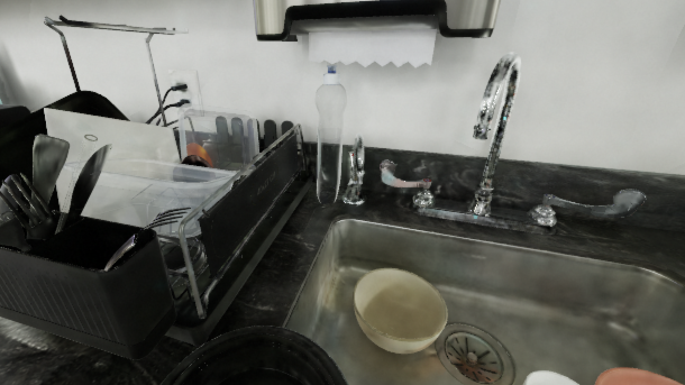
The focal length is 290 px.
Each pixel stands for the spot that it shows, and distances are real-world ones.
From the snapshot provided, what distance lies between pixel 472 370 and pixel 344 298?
9.16 inches

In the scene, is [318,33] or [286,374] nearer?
[286,374]

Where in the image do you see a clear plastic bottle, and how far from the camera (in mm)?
[329,100], 531 mm

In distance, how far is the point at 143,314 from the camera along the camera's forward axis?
0.247 metres

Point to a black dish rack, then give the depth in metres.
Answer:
(204,300), 0.308 metres

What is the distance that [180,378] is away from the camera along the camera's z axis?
0.253m

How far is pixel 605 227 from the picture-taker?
60.5cm

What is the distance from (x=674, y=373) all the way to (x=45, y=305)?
0.795 meters

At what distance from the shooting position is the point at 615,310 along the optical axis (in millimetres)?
564

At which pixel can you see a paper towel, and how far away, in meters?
(422, 39), 0.437 meters

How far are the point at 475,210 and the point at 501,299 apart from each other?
0.173 m

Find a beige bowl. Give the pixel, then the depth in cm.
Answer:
(401,300), 57.1 cm

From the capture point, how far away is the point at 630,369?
434 millimetres

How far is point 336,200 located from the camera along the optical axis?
64.5 cm

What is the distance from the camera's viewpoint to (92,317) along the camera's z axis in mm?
237

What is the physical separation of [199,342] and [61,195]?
0.250 m

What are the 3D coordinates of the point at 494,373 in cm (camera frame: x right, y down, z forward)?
(23.1, 28.2, 50.4)

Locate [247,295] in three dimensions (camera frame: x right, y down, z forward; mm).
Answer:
(-135, 142, 394)

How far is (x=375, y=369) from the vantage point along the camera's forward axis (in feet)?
1.558

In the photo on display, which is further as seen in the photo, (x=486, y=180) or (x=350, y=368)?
(x=486, y=180)
